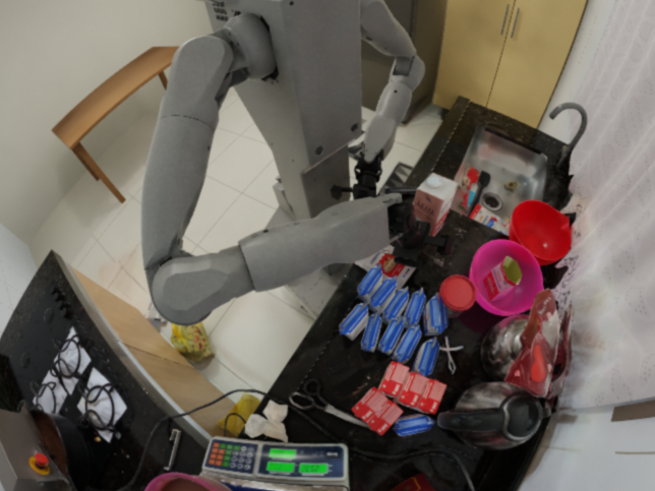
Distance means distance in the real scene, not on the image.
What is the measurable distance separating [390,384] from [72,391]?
993 millimetres

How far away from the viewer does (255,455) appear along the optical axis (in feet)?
1.788

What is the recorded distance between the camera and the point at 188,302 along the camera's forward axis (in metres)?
0.431

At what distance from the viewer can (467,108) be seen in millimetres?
1125

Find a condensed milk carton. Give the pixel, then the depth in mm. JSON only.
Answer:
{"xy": [369, 404], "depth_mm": 534}

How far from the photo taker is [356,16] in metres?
0.492

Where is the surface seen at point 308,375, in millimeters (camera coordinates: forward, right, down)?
(681, -48, 311)

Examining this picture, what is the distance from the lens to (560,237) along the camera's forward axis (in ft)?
2.348

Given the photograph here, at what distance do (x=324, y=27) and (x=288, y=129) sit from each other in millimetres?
274

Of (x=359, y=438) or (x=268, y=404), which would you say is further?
(x=268, y=404)

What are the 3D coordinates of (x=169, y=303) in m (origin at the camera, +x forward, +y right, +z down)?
(0.421, -0.245, 0.089)

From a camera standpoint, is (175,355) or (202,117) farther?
(175,355)

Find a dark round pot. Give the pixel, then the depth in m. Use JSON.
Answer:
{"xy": [73, 442], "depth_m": 0.497}

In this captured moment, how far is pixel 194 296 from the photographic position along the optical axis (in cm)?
43.4

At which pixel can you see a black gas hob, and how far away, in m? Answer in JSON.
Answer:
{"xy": [53, 322], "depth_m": 0.798}

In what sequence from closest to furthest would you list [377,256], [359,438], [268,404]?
[359,438]
[268,404]
[377,256]

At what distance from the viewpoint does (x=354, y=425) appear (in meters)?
0.611

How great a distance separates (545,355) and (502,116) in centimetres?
109.9

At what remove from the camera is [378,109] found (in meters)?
0.934

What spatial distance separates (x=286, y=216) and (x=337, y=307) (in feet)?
2.568
